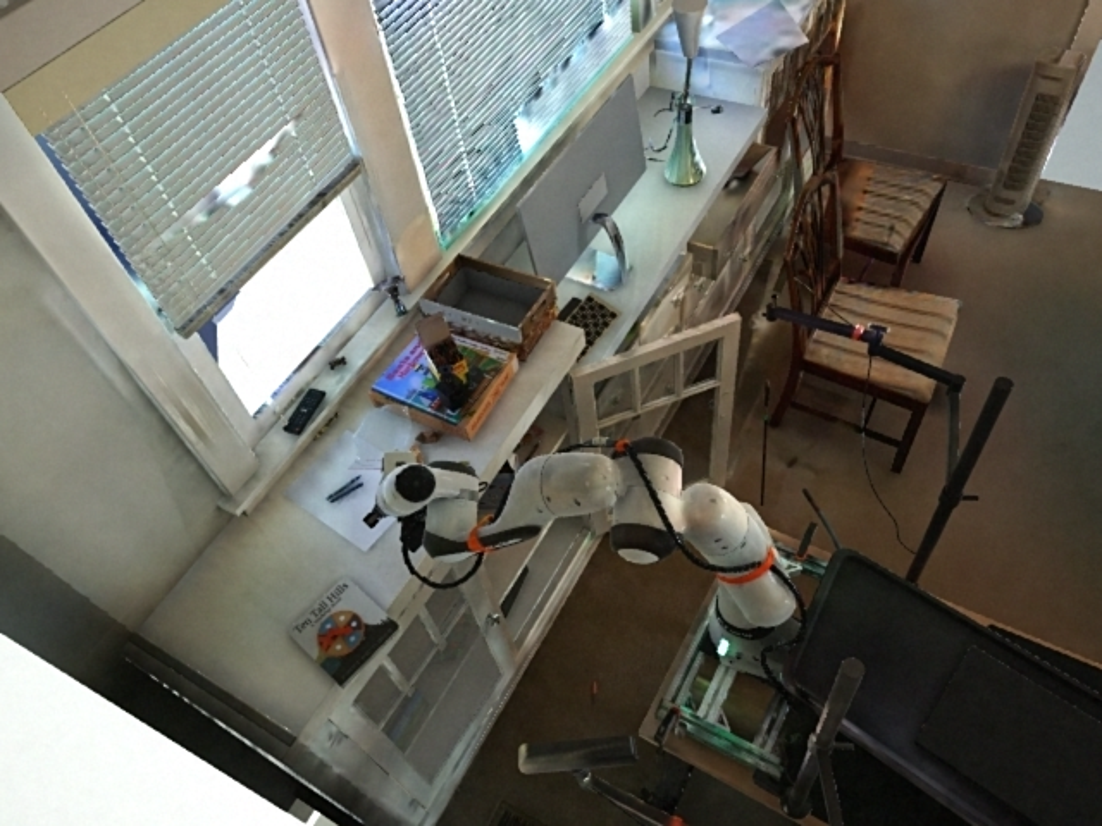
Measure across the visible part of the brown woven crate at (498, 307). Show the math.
Real size ≈ 32.4 cm
Opposite edges: (435, 279), (550, 326)
Size in the image = √((550 - 435)² + (326 - 279)²) = 124 px
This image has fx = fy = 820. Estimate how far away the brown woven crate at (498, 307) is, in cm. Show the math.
Depth = focal length × real size / size in the image = 820 × 32.4 / 124 = 214.3 cm
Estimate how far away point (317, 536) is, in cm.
185.3
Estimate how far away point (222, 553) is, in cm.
185.5
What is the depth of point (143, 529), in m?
1.69
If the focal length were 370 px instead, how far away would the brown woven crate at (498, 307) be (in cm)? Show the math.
Depth = focal length × real size / size in the image = 370 × 32.4 / 124 = 96.7 cm
